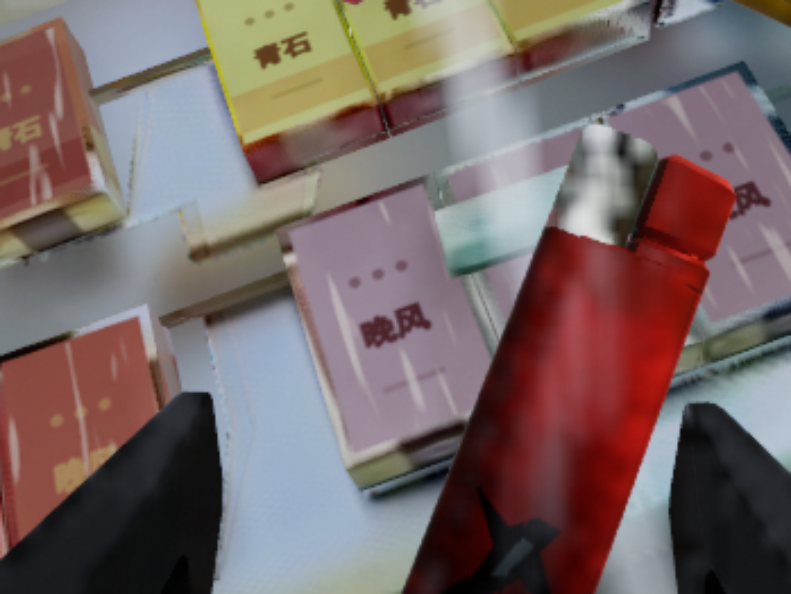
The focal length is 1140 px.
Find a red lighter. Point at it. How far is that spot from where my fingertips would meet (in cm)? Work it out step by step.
Where the fingertips would meet: at (445, 445), depth ≈ 11.0 cm
Red lighter: at (520, 506), depth ≈ 14.8 cm
Ahead = object depth - fingertip depth = 14.8 - 11.0 = 3.8 cm
Right of the fingertips ≈ 1.1 cm
Down from the fingertips ≈ 1.7 cm
Distance = √(ahead² + right² + down²) = √(3.8² + 1.1² + 1.7²) = 4.3 cm
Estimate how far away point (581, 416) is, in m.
0.150
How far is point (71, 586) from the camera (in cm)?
7.3
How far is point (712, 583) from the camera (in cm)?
9.6
